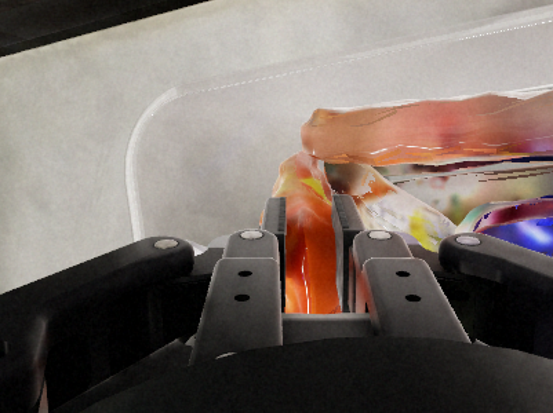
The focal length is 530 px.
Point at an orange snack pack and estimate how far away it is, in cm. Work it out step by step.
Location: (378, 130)
Endpoints: (462, 95), (467, 160)
Span in the image = sqrt((467 - 462)^2 + (160 - 95)^2) = 65 px
Actual span: about 2.5 cm
Depth = focal length * actual span / span in the image = 530 * 2.5 / 65 = 20.4 cm
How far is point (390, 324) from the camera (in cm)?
7.4
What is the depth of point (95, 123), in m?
0.342
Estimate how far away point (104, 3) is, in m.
0.511
